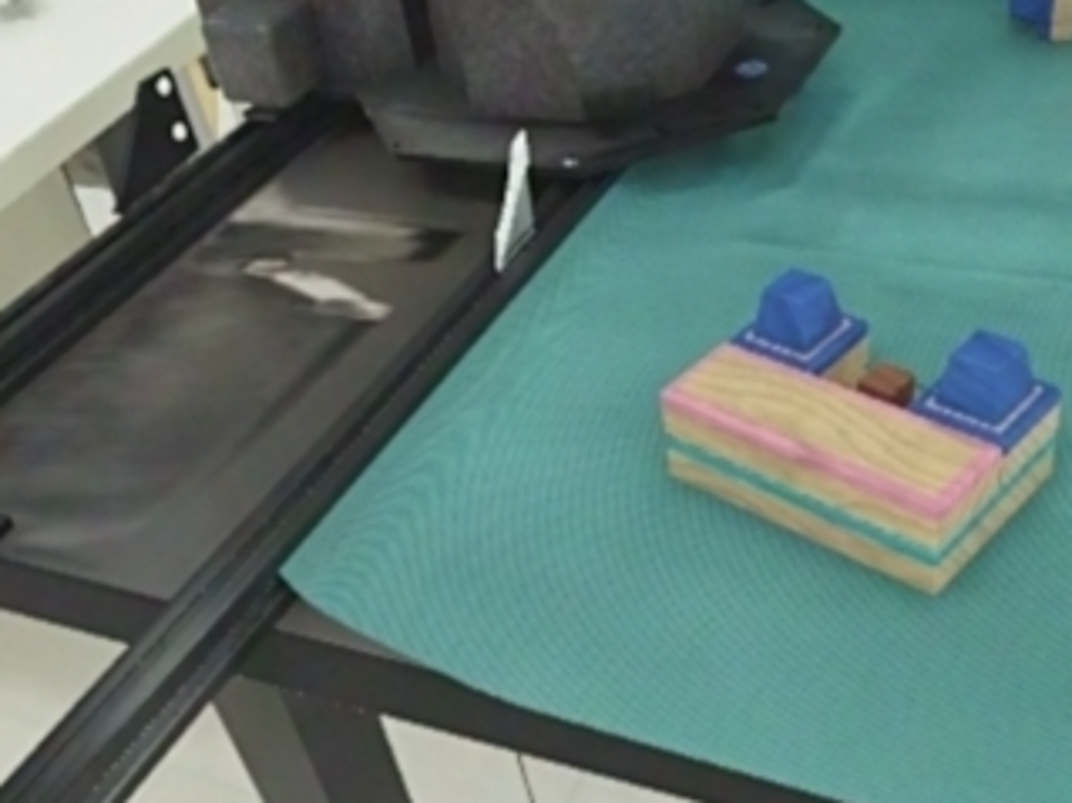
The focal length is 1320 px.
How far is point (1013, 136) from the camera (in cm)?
54.2
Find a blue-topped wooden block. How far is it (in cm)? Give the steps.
Location: (801, 310)
Edge pixels: (791, 369), (825, 279)
Size in pixels = sqrt((825 - 791)**2 + (369 - 279)**2) = 96 px
Actual size ~ 2.8 cm
Distance from the camera = focal length * actual size / size in pixels = 1320 * 2.8 / 96 = 38.5 cm
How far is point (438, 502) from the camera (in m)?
0.418
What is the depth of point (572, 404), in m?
0.447
